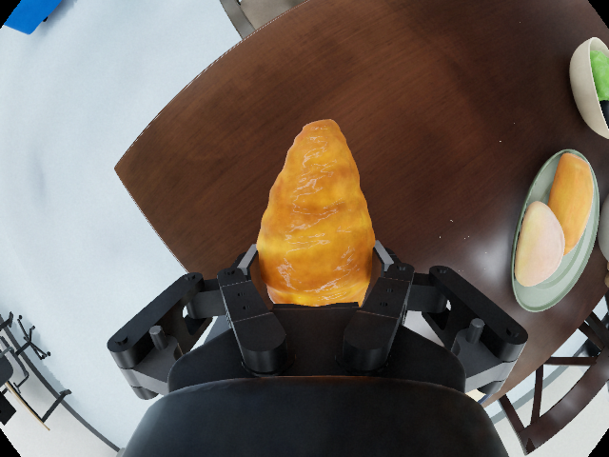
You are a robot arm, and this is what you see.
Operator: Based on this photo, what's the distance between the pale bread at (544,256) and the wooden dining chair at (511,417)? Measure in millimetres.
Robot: 650 millimetres
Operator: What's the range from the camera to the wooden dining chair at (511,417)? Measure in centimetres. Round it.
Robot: 40 centimetres
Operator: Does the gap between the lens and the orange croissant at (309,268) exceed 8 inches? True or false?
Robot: false
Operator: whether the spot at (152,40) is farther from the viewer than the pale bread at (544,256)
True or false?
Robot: true
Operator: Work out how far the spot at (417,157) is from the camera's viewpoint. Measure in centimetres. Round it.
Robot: 24 centimetres
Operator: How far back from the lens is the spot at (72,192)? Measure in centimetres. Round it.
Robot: 103 centimetres
